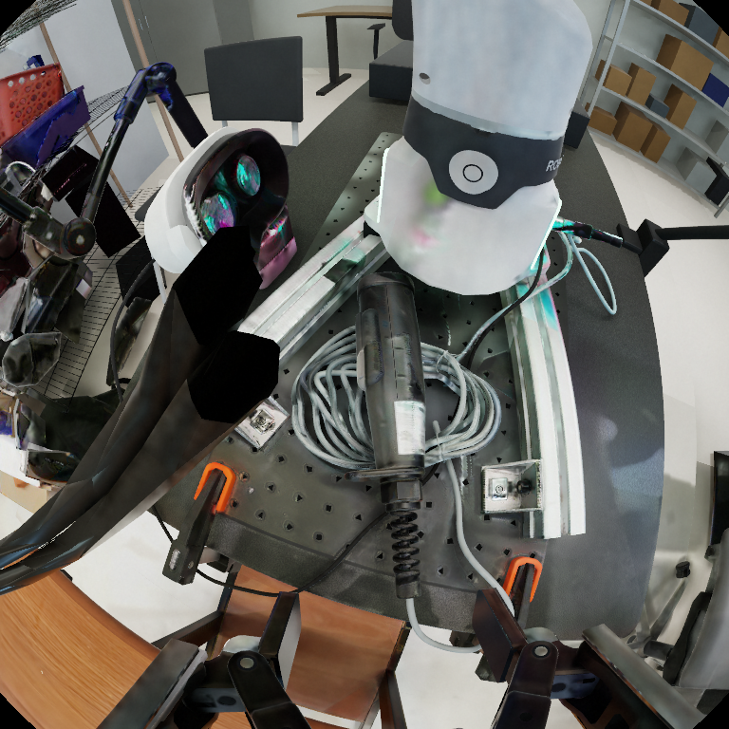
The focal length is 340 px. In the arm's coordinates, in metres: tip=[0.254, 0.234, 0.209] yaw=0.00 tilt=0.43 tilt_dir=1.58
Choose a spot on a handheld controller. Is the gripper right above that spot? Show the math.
Handheld controller: pixel (392, 426)
Going straight down, the gripper lands at: (378, 562)
Gap right in the image ~ 0.009 m
Gap up in the image ~ 0.099 m
Image right, in the arm's axes = (cos(yaw), sin(yaw)) = (cos(0.00), sin(0.00)) = (1.000, 0.000)
Image up, in the arm's axes = (-sin(yaw), cos(yaw)) = (0.000, 1.000)
Move = gap right * image right + gap up * image up = 0.009 * (1.000, 0.000) + 0.099 * (0.000, 1.000) = (0.009, 0.099) m
Goal = tip + move = (0.254, 0.234) + (0.009, 0.099) = (0.263, 0.333) m
Distance to move = sqrt(0.009**2 + 0.099**2) = 0.099 m
Lined up (within 0.02 m)? 0.099 >= 0.02, so no
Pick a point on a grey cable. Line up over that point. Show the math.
Grey cable: pixel (461, 378)
Going straight down, the gripper lands at: (378, 562)
Gap right in the image ~ 0.067 m
Gap up in the image ~ 0.141 m
Image right, in the arm's axes = (cos(yaw), sin(yaw)) = (cos(0.00), sin(0.00)) = (1.000, 0.000)
Image up, in the arm's axes = (-sin(yaw), cos(yaw)) = (0.000, 1.000)
Move = gap right * image right + gap up * image up = 0.067 * (1.000, 0.000) + 0.141 * (0.000, 1.000) = (0.067, 0.141) m
Goal = tip + move = (0.254, 0.234) + (0.067, 0.141) = (0.321, 0.375) m
Distance to move = sqrt(0.067**2 + 0.141**2) = 0.156 m
Lined up before moving (within 0.02 m)? 0.156 >= 0.02, so no
